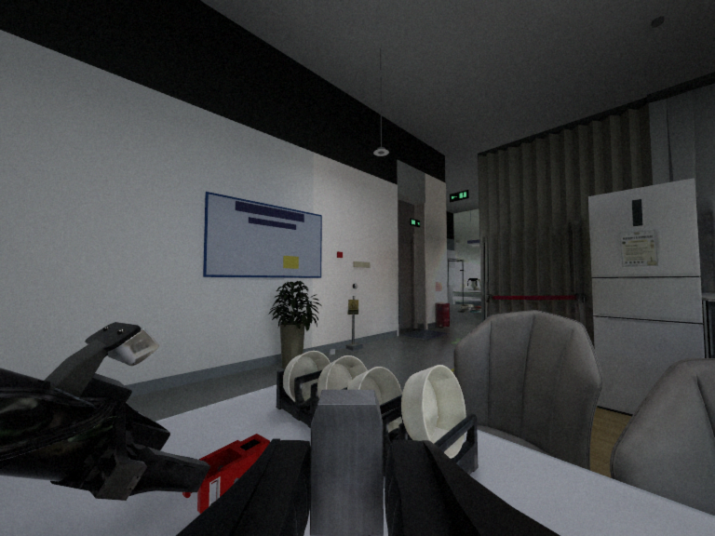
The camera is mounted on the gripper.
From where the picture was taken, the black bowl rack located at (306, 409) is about 540 mm away.
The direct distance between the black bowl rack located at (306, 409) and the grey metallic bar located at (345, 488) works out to 525 mm.
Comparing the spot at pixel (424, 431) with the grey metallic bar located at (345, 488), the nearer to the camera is the grey metallic bar located at (345, 488).
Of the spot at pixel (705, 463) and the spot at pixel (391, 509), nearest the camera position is the spot at pixel (391, 509).
